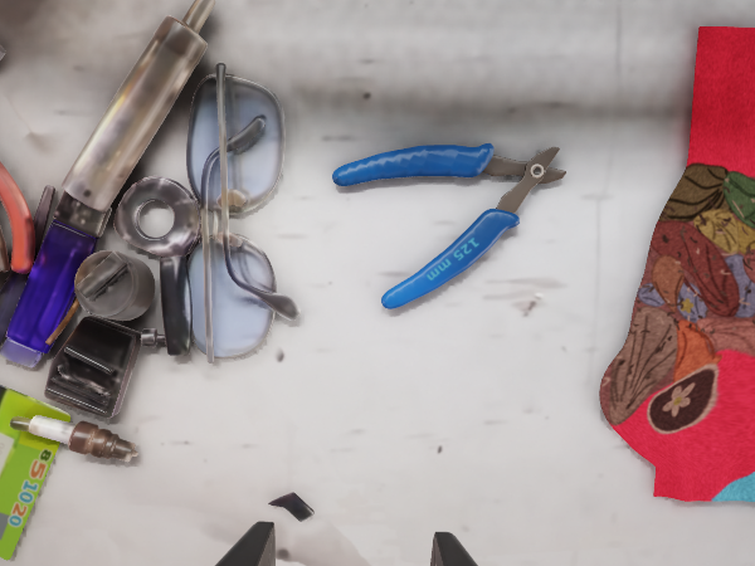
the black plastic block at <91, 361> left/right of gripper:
left
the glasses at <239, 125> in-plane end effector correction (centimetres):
7 left / 3 up
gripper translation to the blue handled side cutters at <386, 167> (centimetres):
1 right / 1 up / 24 forward
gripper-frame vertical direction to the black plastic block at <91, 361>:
down
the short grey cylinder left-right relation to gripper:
left
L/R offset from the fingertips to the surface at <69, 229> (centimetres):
15 left
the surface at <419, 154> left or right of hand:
right
